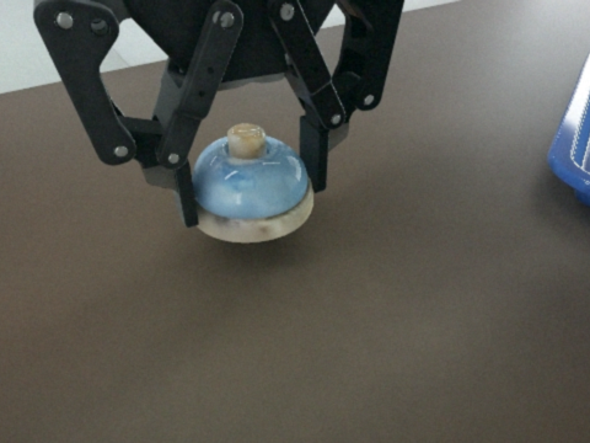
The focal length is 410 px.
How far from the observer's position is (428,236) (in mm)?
236

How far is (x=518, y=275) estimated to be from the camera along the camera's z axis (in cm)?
21.5

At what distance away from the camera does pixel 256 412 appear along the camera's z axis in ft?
0.517

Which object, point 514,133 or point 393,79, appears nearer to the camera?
point 514,133

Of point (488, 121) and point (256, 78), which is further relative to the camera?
point (488, 121)

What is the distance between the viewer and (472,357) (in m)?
0.178

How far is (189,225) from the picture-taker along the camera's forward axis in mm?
198

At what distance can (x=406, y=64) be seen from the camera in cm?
44.8

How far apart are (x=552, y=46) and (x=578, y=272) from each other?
0.408 metres

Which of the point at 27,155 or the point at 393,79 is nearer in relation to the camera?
the point at 27,155

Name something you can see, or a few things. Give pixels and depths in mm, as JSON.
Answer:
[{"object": "light blue domed disc", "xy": [236, 195], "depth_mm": 189}]

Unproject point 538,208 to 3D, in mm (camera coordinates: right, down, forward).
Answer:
(151, -8, 258)

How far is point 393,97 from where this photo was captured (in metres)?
0.381

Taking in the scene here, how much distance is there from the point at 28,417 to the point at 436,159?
0.907ft

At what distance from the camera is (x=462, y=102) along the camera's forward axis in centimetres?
37.6

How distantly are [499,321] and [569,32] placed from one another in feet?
1.754

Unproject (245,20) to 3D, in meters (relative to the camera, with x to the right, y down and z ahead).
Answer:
(-0.018, -0.074, 0.152)

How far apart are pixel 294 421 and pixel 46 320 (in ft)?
0.398
